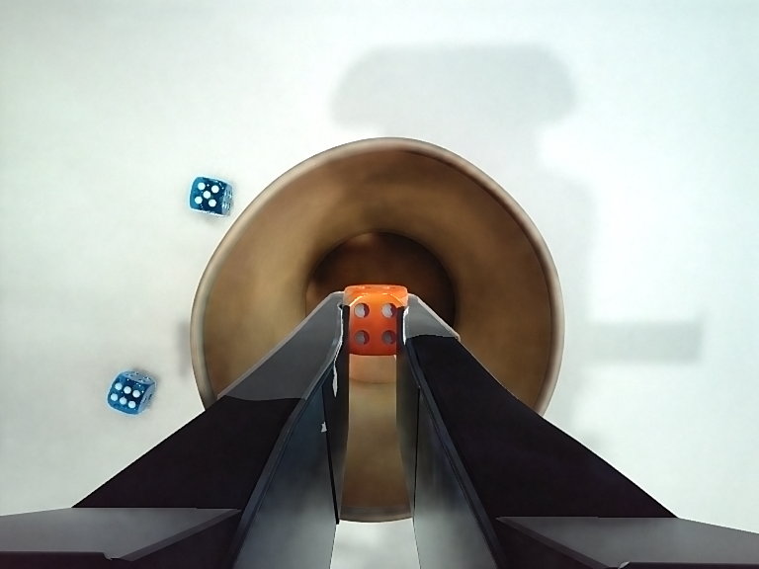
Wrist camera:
- How far is the blue die at 136,389 from the tool's pointing line, up or down, in the wrist camera image? Answer in a sentence.
- Nudge it 7.1 centimetres down.
- After a 11 centimetres push forward along its pointing axis, is the end effector still shy of the blue die at 136,389? Reply YES or NO.
- NO
- By how much, and which way, is the blue die at 136,389 off to the side of the gripper? Answer in a sentence.
- It comes to 8.2 centimetres to the left.
